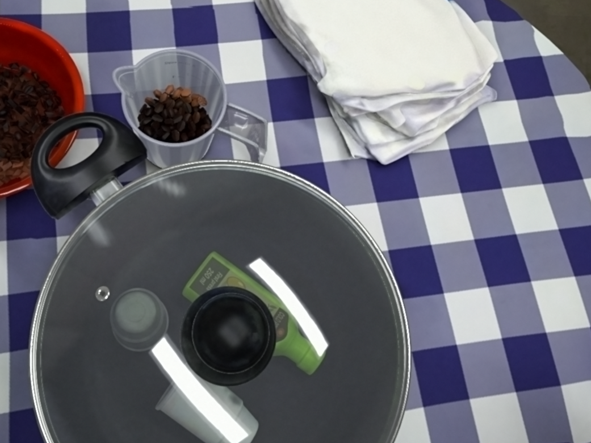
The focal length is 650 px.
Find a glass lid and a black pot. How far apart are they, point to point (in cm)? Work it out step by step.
Glass lid: pixel (187, 284), depth ≈ 41.2 cm
Black pot: pixel (88, 182), depth ≈ 45.3 cm
Gap in the image plane ≈ 9.6 cm
Depth gap = 45.3 − 41.2 = 4.1 cm
Distance = √(gap in the image plane² + depth gap²) = √(9.6² + 4.1²) = 10.4 cm
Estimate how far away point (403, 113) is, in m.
0.588
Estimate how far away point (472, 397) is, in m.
0.530
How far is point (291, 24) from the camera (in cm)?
60.1
